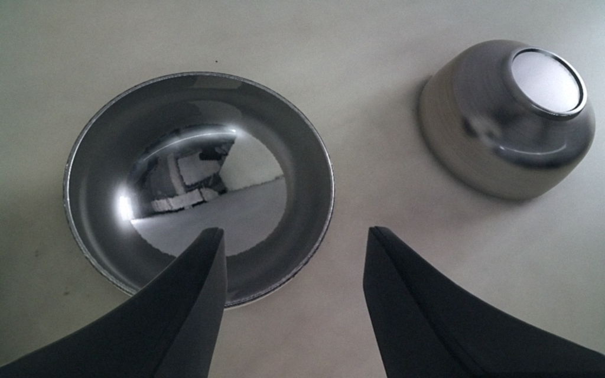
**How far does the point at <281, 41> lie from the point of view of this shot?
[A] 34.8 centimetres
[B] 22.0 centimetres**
A

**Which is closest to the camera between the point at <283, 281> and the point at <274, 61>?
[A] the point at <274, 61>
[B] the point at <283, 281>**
B

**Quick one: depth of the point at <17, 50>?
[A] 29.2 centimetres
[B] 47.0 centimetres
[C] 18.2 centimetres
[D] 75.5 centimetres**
A

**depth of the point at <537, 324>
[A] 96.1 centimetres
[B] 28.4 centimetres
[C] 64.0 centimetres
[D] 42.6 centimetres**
B

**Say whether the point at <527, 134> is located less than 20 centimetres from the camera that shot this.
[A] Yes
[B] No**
B

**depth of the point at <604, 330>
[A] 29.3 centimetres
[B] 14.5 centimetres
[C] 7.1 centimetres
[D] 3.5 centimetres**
A

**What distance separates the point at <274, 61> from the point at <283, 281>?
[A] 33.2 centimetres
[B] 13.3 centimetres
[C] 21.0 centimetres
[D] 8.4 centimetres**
C

